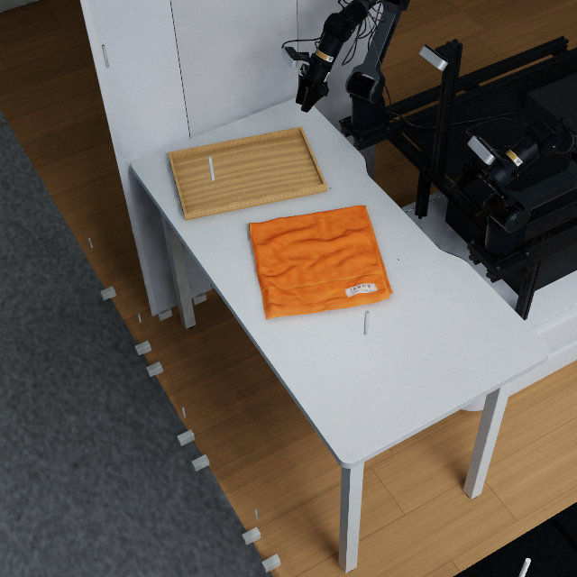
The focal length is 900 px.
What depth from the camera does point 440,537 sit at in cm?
265.7

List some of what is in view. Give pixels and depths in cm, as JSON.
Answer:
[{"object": "wooden tray", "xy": [266, 199], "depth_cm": 251.1}, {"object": "orange towel", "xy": [341, 248], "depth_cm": 239.0}]

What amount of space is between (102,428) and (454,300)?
4.242ft

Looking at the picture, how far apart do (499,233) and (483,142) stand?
26.5 cm

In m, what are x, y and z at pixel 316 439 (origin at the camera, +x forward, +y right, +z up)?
(2.887, 0.091, -0.486)

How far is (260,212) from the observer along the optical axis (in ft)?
8.21

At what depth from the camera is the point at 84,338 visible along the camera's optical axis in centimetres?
317.5

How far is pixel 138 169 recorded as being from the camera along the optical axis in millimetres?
2633

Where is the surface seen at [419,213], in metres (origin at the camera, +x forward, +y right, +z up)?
(3.010, 0.440, 0.253)

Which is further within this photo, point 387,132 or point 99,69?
point 387,132

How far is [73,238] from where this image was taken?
349.8 cm

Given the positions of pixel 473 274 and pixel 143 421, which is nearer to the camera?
pixel 473 274

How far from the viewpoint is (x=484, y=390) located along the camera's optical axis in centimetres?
209.7

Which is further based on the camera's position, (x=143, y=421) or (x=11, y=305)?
(x=11, y=305)

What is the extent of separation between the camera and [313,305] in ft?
7.43

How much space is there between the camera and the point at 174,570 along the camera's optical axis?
261.1 centimetres

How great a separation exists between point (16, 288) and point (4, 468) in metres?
0.76

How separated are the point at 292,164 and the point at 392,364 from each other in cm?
75.4
